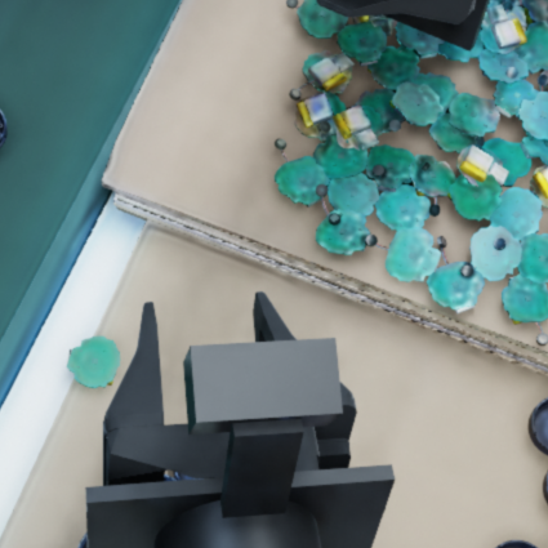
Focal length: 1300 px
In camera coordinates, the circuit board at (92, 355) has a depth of sixty-two centimetres.
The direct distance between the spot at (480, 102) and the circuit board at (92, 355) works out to twenty-three centimetres.
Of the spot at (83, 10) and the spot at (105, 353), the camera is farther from the spot at (83, 10).
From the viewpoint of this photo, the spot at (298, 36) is sixty-eight centimetres away.
